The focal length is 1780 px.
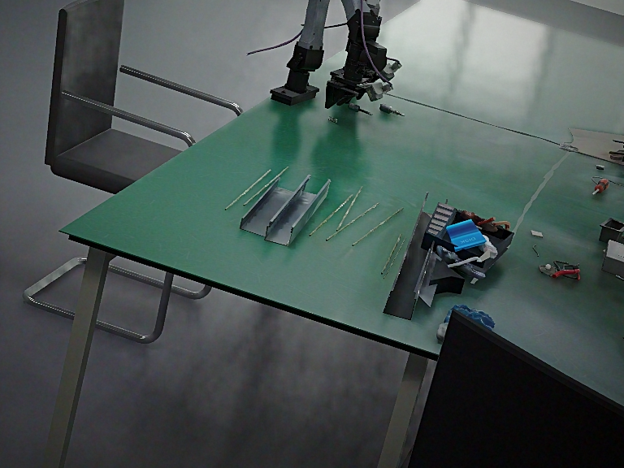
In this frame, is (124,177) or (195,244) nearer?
(195,244)

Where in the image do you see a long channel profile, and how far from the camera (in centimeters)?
(418, 281), 401.1 centimeters

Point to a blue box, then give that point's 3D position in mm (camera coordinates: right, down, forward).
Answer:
(471, 238), at (380, 11, 4238)

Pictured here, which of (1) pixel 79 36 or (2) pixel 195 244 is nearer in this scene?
(2) pixel 195 244

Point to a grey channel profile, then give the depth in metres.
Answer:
(291, 226), 4.243 metres

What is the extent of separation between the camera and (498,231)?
4.435 metres

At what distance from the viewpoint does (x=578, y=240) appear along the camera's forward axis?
4.723m

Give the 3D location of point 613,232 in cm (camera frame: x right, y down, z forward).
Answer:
(80.4, -0.3, 475.0)

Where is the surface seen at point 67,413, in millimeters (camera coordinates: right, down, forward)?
(-558, 409, 4073)

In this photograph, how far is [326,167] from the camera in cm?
479.4

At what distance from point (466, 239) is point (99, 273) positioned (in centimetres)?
88.8

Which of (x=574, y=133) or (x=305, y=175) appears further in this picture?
(x=574, y=133)

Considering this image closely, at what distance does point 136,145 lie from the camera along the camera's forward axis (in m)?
5.500

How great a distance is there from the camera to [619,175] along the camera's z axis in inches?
216.77

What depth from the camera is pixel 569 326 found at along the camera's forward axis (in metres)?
4.062

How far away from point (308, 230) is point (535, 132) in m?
1.713

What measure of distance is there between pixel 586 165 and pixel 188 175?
62.58 inches

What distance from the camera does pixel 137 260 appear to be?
3.888 meters

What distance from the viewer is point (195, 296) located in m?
5.690

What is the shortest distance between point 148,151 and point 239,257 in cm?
158.6
